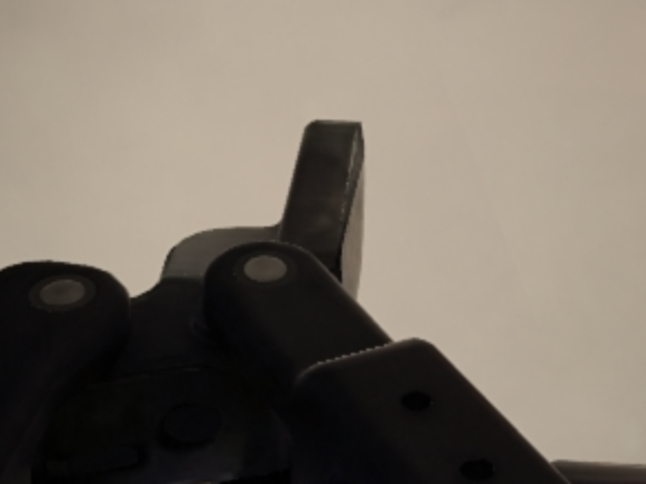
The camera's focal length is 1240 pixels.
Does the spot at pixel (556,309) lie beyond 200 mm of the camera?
Yes.

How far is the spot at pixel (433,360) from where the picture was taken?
From where the picture was taken, the spot at pixel (433,360) is about 99 mm away.

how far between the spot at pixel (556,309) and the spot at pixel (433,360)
Between the spot at pixel (556,309) and the spot at pixel (433,360), the distance is 344 mm.

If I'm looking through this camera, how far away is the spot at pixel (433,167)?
The estimated depth of the spot at pixel (433,167) from the camera is 415 mm.

